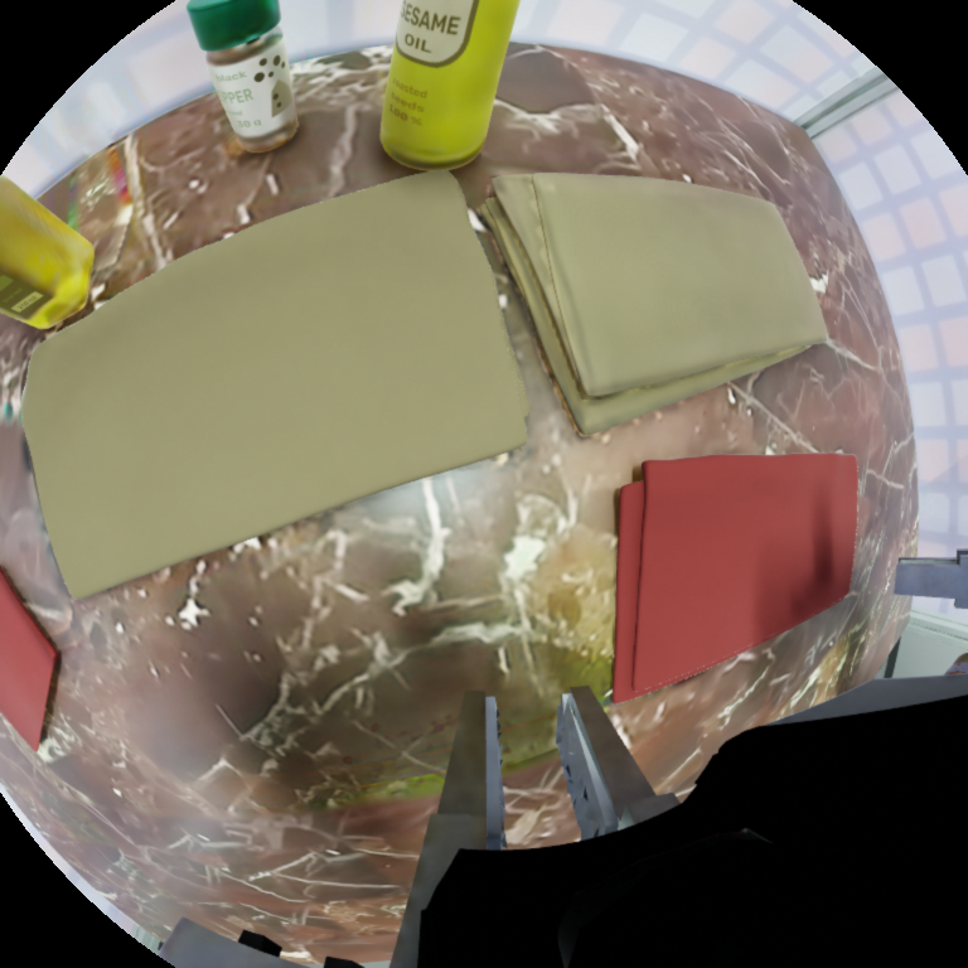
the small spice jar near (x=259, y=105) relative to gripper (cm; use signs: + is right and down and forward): (-11.1, -22.1, +3.2)
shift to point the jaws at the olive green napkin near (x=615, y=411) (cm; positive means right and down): (+4.9, -8.0)
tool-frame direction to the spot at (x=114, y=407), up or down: up
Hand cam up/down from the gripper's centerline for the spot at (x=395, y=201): up
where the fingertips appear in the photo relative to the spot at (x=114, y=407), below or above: below
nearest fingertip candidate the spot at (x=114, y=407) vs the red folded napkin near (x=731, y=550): red folded napkin near (x=731, y=550)
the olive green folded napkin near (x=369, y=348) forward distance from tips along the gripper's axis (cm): 7.3
